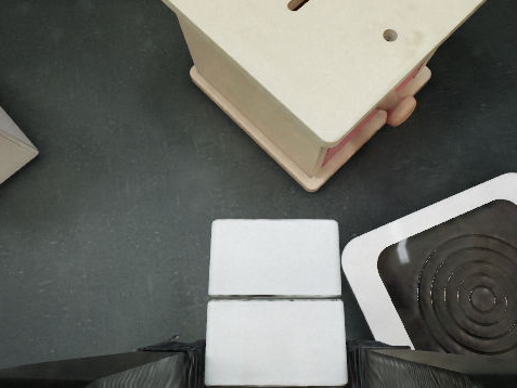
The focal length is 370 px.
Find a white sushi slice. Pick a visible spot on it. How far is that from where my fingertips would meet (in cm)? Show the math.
Where the fingertips would meet: pixel (275, 349), depth ~ 12.5 cm
White sushi slice: pixel (240, 357), depth ~ 9.6 cm
Forward = object depth - fingertip depth = 9.6 - 12.5 = -2.9 cm
Right of the fingertips ~ -0.9 cm
Down from the fingertips ~ -1.0 cm
Total distance = sqrt(forward**2 + right**2 + down**2) = sqrt((-2.9)**2 + (-0.9)**2 + (-1.0)**2) = 3.2 cm
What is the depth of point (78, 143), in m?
0.31
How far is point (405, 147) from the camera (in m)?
0.31
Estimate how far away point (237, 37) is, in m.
0.21
